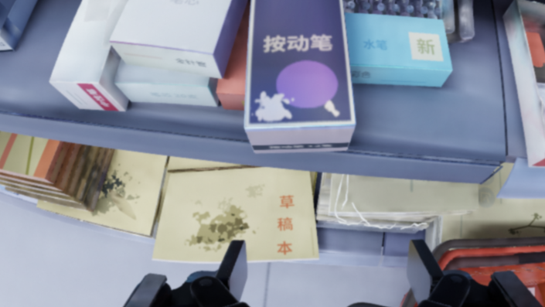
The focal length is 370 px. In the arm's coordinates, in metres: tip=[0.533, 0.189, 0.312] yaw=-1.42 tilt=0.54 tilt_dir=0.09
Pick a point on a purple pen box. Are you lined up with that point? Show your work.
Purple pen box: pixel (308, 80)
Spot straight below the gripper: (310, 258)
Error right in the image: about -0.010 m
Error up in the image: about 0.078 m
Image right, in the arm's axes = (cos(yaw), sin(yaw)) = (cos(-1.42), sin(-1.42)) = (0.150, -0.989)
Image up, in the arm's axes = (-sin(yaw), cos(yaw)) = (0.989, 0.150)
Move = error right * image right + error up * image up = -0.010 * (0.150, -0.989) + 0.078 * (0.989, 0.150) = (0.076, 0.022) m
New position = tip + move = (0.533, 0.189) + (0.076, 0.022) = (0.609, 0.211) m
Length of the move = sqrt(0.076^2 + 0.022^2) = 0.079 m
Lined up (within 0.02 m)? 0.079 >= 0.02, so no
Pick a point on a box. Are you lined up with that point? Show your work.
Box: pixel (194, 18)
Spot straight below the gripper: (310, 258)
Error right in the image: about -0.075 m
Error up in the image: about 0.122 m
Image right, in the arm's axes = (cos(yaw), sin(yaw)) = (cos(-1.42), sin(-1.42)) = (0.150, -0.989)
Image up, in the arm's axes = (-sin(yaw), cos(yaw)) = (0.989, 0.150)
Move = error right * image right + error up * image up = -0.075 * (0.150, -0.989) + 0.122 * (0.989, 0.150) = (0.109, 0.092) m
New position = tip + move = (0.533, 0.189) + (0.109, 0.092) = (0.642, 0.281) m
Length of the move = sqrt(0.109^2 + 0.092^2) = 0.143 m
Lined up (within 0.02 m)? 0.143 >= 0.02, so no
